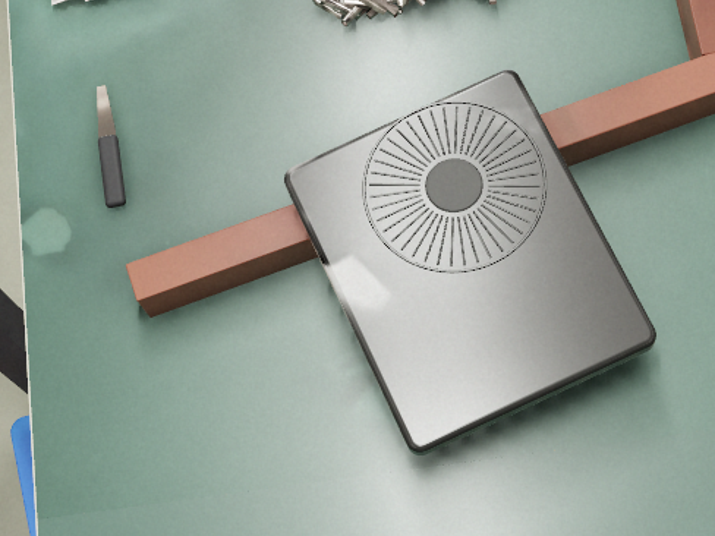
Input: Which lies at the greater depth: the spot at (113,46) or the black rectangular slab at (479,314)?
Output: the spot at (113,46)
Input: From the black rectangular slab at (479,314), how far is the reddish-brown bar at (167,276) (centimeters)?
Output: about 18.9 cm
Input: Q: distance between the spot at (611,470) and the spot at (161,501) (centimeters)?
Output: about 26.6 cm
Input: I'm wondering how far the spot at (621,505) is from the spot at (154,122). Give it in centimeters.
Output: about 38.2 cm
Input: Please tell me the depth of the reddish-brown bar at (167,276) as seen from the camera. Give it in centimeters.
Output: about 91.7 cm
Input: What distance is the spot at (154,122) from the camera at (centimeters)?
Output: about 99.3 cm
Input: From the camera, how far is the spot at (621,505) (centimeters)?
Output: about 88.4 cm
